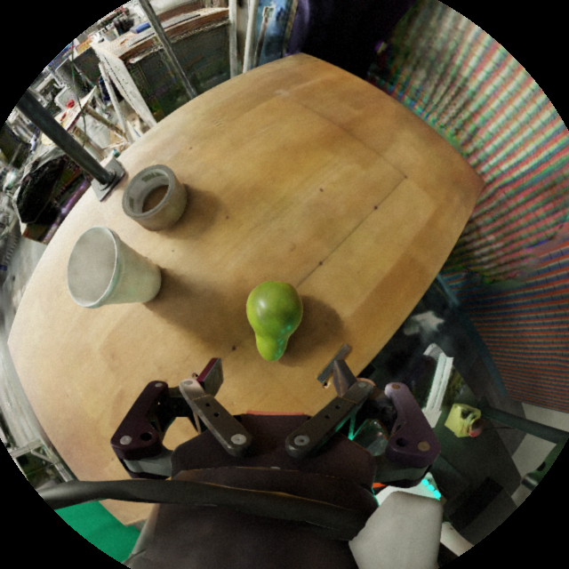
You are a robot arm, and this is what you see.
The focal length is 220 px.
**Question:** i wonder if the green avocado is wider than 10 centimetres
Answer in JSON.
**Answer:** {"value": false}

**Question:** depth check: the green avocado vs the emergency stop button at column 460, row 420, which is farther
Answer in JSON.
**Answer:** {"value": "emergency stop button"}

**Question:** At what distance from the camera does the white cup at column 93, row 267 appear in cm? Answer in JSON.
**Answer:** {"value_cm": 20.8}

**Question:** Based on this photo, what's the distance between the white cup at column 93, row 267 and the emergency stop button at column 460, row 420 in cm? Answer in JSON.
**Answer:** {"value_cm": 68.0}

